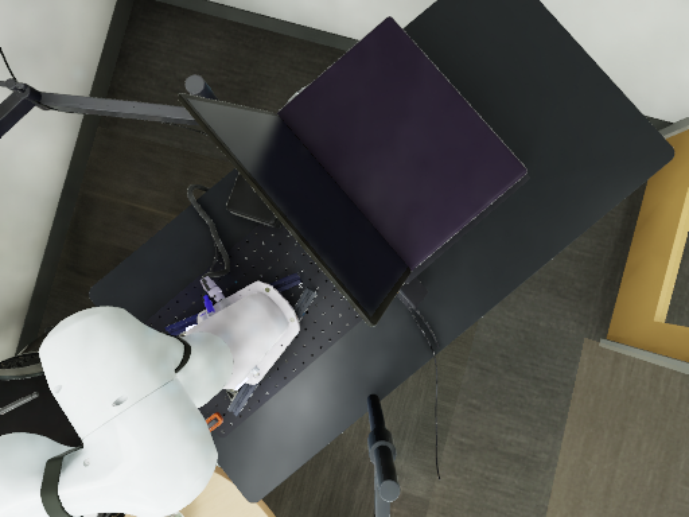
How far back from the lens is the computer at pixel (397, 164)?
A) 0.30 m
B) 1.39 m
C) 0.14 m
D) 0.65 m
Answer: D)
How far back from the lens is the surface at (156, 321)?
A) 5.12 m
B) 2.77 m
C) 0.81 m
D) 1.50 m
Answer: C)
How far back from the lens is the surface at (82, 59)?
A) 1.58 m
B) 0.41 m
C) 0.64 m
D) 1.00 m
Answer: A)
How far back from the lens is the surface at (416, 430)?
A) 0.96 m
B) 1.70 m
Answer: B)
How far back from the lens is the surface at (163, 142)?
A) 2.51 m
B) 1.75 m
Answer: B)
